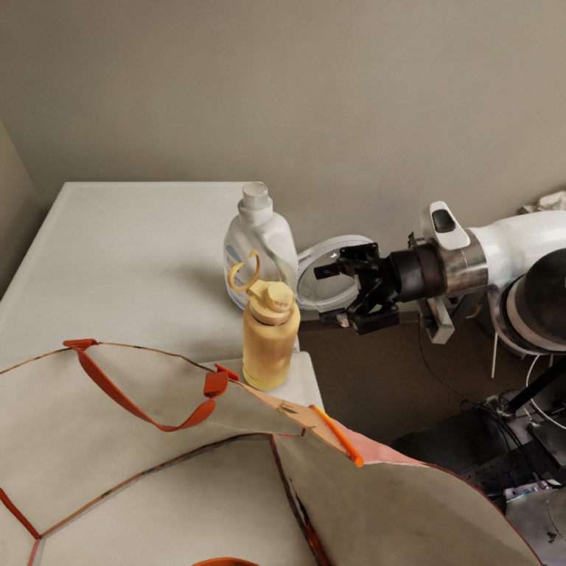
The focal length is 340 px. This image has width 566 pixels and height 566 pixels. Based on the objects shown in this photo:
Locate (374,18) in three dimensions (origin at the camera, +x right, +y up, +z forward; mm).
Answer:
(280, 809, 1026)

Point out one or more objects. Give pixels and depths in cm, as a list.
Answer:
- yellow water bottle (260,367): 58.2 cm

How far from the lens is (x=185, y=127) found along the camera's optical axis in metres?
1.161

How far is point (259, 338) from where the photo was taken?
0.515 m

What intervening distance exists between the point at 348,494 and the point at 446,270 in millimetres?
301

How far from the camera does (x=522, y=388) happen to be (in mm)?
1109

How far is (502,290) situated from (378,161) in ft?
3.582

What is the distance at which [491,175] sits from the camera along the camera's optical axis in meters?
1.529

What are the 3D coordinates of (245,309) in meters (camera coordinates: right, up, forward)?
(-0.059, -0.042, 0.531)

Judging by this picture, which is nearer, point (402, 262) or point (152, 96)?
point (402, 262)

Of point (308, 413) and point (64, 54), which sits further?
point (64, 54)

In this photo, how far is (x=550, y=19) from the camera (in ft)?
3.645

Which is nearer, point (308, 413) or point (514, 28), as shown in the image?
point (308, 413)

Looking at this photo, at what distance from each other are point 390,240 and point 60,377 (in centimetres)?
160.1

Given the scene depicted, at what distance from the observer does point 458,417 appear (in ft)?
3.415

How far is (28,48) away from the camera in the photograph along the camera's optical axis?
3.087 feet

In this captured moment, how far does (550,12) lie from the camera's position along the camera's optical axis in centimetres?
109.5

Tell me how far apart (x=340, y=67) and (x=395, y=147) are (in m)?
0.392
